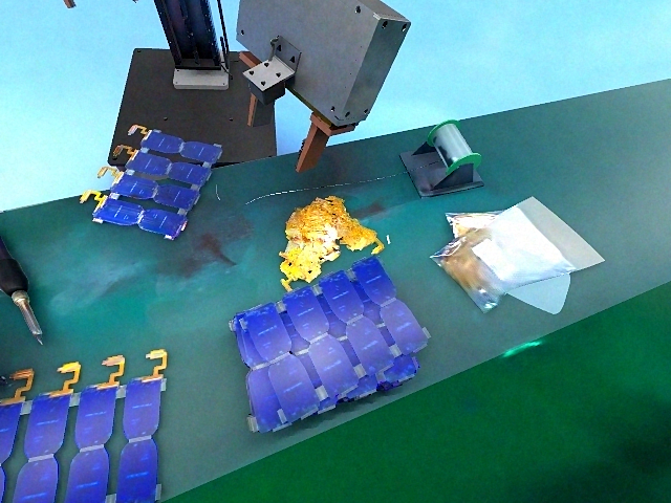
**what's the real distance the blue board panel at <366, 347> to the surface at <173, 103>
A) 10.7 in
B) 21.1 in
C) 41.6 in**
C

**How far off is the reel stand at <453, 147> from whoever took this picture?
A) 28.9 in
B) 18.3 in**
B

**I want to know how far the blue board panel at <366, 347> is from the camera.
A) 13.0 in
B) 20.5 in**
A

